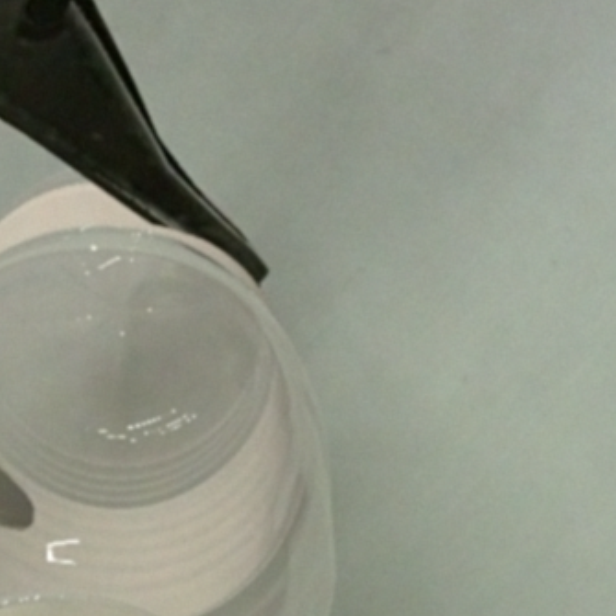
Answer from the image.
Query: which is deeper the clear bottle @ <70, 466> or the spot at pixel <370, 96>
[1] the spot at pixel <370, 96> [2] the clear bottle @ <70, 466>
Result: [1]
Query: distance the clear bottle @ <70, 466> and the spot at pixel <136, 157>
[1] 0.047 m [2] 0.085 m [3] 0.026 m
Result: [2]
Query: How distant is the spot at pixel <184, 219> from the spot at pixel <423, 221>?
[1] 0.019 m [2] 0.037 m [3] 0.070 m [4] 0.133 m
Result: [4]
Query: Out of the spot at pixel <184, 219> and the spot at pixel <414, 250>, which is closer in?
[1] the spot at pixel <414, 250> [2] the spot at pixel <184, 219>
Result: [2]
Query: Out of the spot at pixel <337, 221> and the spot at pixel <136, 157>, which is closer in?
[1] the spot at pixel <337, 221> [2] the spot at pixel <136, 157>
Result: [2]
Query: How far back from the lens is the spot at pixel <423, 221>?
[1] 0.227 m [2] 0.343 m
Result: [2]
